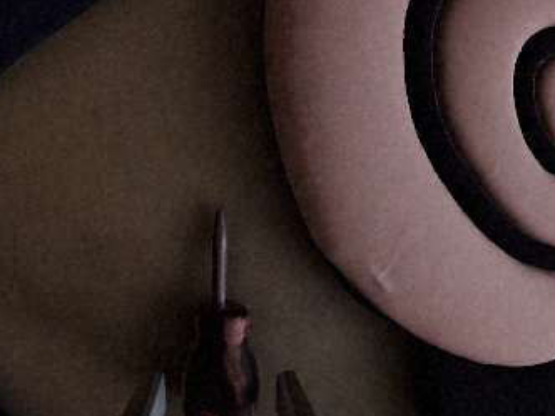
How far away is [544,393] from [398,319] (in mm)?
115

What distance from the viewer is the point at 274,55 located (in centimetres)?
14.1

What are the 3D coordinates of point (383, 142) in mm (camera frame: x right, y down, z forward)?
(37, -22, 147)

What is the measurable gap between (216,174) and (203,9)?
6.5cm

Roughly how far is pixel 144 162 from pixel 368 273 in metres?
0.097

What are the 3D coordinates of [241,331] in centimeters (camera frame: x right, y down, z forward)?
(-1.4, 4.9, 16.7)

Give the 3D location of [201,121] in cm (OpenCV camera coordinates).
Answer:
(-2.9, -3.3, 16.1)

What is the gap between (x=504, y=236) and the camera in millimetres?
169

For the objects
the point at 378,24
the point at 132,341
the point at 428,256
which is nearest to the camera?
the point at 378,24

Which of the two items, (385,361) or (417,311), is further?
(385,361)

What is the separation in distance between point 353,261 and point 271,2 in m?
0.099

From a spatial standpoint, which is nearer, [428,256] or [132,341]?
[428,256]

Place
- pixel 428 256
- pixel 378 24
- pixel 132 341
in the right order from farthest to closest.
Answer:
1. pixel 132 341
2. pixel 428 256
3. pixel 378 24

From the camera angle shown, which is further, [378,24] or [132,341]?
[132,341]

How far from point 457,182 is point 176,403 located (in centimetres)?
16.1

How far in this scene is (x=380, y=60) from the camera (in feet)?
0.460

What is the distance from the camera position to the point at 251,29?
0.507ft

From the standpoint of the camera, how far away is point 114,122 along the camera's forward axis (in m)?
0.157

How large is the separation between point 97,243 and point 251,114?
83 mm

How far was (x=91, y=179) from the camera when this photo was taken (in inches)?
6.35

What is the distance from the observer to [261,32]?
6.12 inches

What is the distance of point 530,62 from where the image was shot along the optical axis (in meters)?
0.151

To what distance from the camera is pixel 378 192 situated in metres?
0.151
